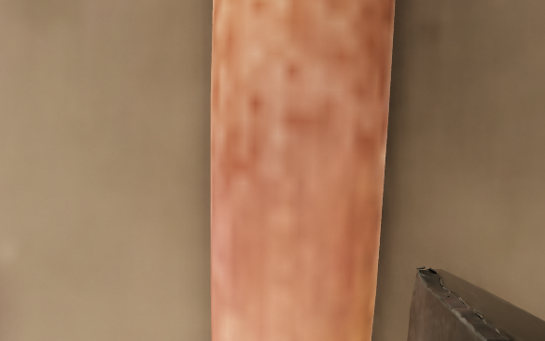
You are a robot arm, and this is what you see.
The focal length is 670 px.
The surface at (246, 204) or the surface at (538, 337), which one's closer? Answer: The surface at (538, 337)
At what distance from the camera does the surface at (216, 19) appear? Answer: 0.097 metres
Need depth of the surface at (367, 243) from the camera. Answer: 0.096 metres
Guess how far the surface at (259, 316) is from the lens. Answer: 0.093 metres
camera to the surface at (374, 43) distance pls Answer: 0.093 metres
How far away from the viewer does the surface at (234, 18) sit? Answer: 0.093 metres
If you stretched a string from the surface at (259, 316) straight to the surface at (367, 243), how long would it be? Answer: 0.019 metres
